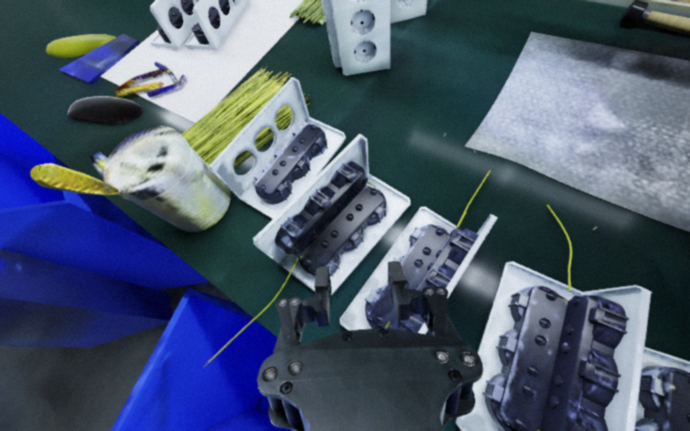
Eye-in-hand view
camera to the round holder seen at 175,169 distance pls
A rough figure will do.
About 33 cm.
What's the depth of the spot at pixel 191,373 in this frame? A rough figure will do.
About 59 cm.
how far is the grey sheet seen at 599,127 from the round holder seen at 175,169 in real life
A rough figure will do.
About 57 cm.
Tell me the distance from the viewpoint to the socket assembly seen at 302,145. A rough figure will do.
About 43 cm.
From the camera, how far is the grey sheet seen at 599,127? A rough figure will do.
About 40 cm.
Which of the spot at pixel 527,350 and the spot at pixel 274,17 is the camera farther from?
The spot at pixel 274,17.
how far away is the spot at pixel 527,350 from the socket assembly seen at 302,145
A rough figure will do.
About 38 cm.
Is the spot at pixel 456,406 or is the spot at pixel 246,287 the farther one from the camera?
The spot at pixel 246,287.
